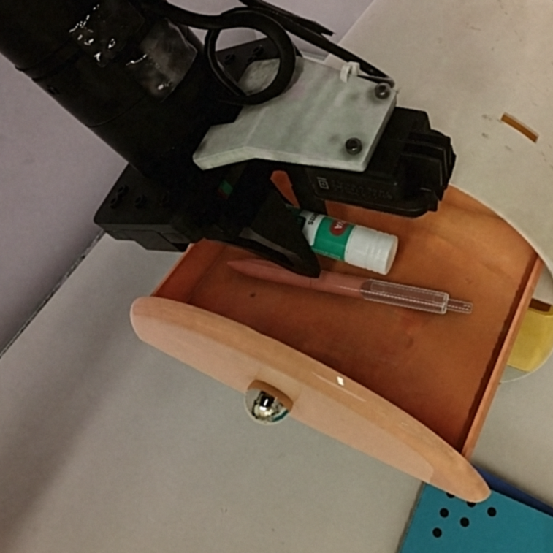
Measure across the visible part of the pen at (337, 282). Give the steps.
Actual span ≈ 14.7 cm
Edges: (227, 262), (471, 308)
Span in pixels = √((471 − 227)² + (308 − 262)²) = 248 px
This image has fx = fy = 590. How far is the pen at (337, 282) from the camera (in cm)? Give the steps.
Distance = focal length × actual span ÷ span in pixels = 590 × 14.7 ÷ 248 = 35.0 cm
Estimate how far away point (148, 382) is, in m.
0.527
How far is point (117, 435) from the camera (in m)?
0.505
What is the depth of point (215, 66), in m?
0.227
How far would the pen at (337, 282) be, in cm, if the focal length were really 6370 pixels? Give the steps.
Distance = focal length × actual span ÷ span in pixels = 6370 × 14.7 ÷ 248 = 377.6 cm
